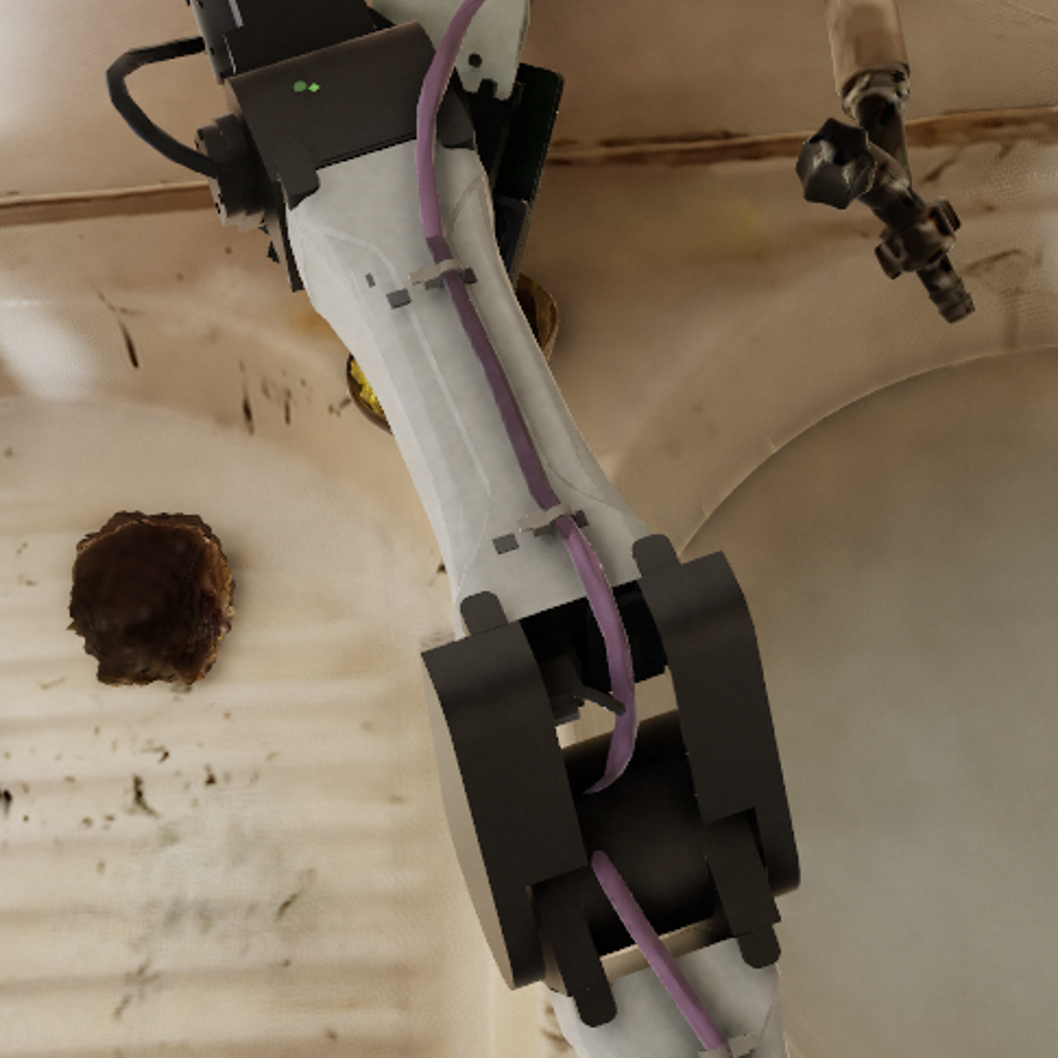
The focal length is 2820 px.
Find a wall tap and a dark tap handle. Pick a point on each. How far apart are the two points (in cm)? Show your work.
Wall tap: at (873, 88), depth: about 105.5 cm
Dark tap handle: at (838, 158), depth: about 100.5 cm
Offset in the image plane: about 3.7 cm
Depth offset = 105.5 - 100.5 = 5.0 cm
Total distance = sqrt(offset in the image plane^2 + depth offset^2) = sqrt(3.7^2 + 5.0^2) = 6.2 cm
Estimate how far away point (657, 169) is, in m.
1.248
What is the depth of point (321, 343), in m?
1.251
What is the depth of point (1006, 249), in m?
1.268
